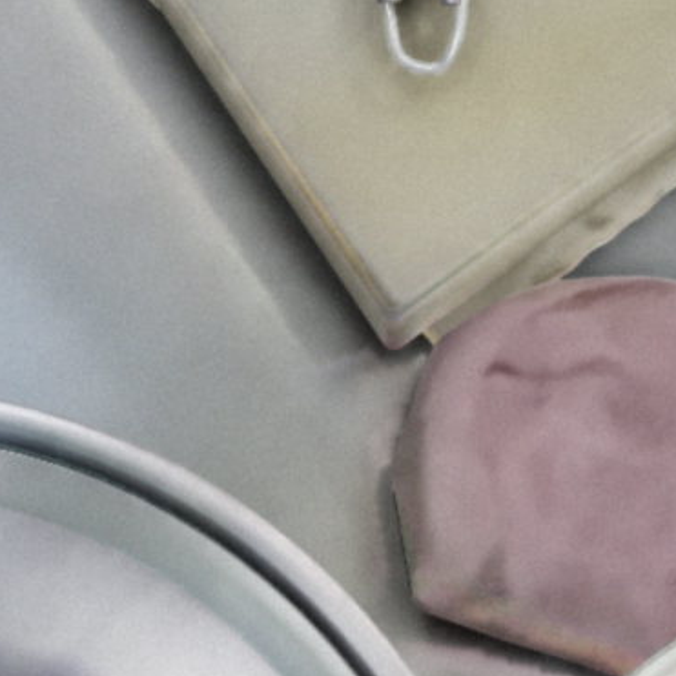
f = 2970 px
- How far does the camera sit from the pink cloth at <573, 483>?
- 87.1cm
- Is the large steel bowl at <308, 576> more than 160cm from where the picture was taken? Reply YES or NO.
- NO
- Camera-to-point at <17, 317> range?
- 92.4cm
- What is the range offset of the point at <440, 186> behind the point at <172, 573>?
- 12.2cm
